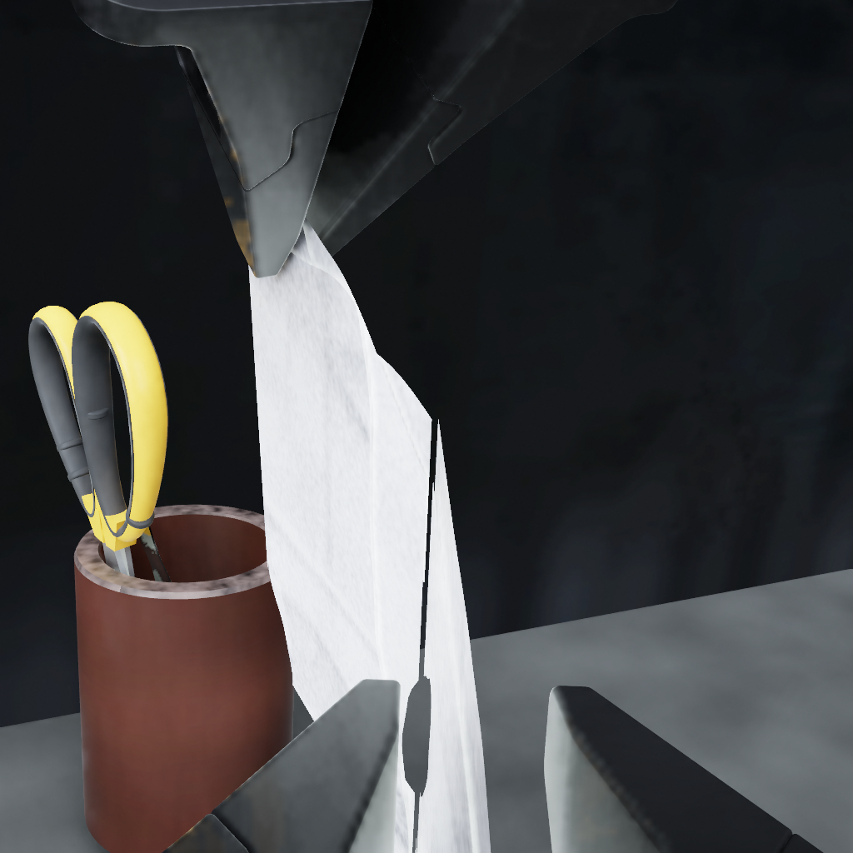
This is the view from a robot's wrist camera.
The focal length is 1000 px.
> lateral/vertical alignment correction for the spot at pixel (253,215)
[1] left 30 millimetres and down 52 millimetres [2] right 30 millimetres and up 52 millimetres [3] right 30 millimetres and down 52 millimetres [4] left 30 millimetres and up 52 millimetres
[4]
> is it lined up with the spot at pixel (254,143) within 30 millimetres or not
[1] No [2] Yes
[1]
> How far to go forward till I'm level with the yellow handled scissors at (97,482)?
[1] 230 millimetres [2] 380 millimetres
[1]
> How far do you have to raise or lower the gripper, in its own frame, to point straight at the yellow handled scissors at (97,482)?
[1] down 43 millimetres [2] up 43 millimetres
[1]
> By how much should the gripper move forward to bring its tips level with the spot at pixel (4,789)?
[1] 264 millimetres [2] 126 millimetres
[1]
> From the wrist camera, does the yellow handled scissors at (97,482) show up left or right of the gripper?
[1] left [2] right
[1]
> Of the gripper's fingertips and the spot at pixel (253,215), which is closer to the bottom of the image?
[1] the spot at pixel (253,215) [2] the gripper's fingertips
[2]
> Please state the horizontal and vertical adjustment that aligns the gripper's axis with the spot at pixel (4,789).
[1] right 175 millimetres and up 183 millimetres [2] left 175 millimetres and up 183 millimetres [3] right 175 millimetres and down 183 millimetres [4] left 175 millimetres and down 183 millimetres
[4]
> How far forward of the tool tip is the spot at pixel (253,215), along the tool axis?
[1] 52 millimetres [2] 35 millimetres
[1]
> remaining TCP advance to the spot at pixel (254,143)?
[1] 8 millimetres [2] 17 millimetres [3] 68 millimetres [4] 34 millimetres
[4]
